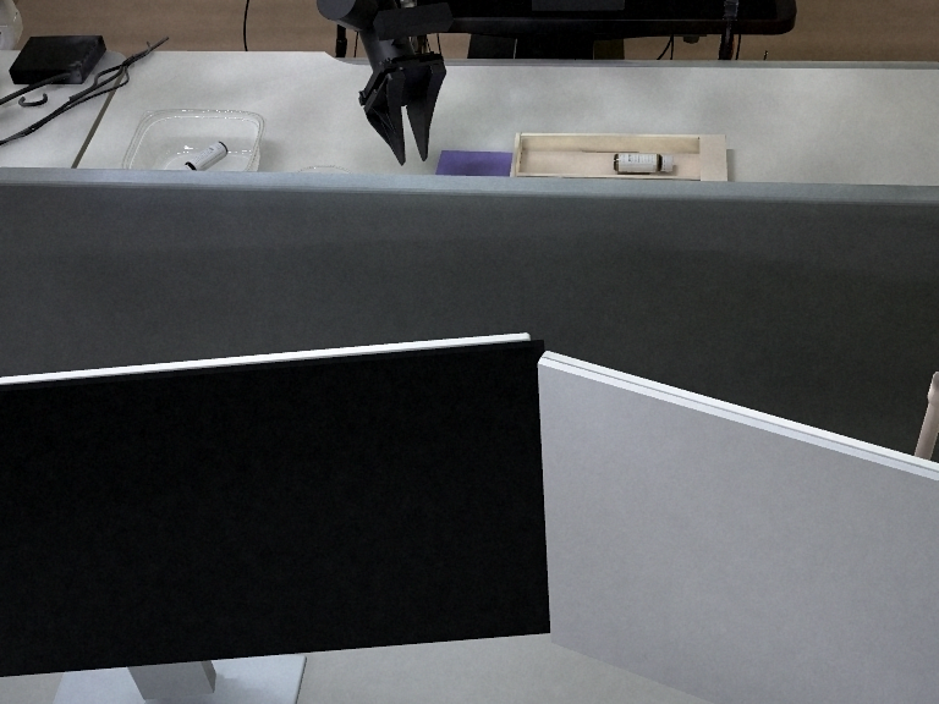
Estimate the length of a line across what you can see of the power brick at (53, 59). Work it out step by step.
True span ≈ 12.5 cm
Endpoints: (16, 59), (99, 59)
Span in the image = 99 - 16 = 83 px
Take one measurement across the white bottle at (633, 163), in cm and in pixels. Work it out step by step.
True span ≈ 6.4 cm
Endpoints: (613, 163), (662, 163)
Span in the image = 662 - 613 = 49 px
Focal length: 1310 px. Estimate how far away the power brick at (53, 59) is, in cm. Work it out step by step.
Distance from the camera = focal length · true span / span in the image = 1310 · 12.5 / 83 = 197.3 cm
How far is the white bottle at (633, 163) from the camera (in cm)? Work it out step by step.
Distance from the camera = focal length · true span / span in the image = 1310 · 6.4 / 49 = 171.1 cm
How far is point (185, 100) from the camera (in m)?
1.963
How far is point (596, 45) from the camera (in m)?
2.697
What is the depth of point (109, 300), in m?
1.286
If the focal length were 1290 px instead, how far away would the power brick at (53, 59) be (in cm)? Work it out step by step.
Distance from the camera = focal length · true span / span in the image = 1290 · 12.5 / 83 = 194.3 cm
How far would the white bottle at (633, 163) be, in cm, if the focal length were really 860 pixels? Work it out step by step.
Distance from the camera = focal length · true span / span in the image = 860 · 6.4 / 49 = 112.3 cm
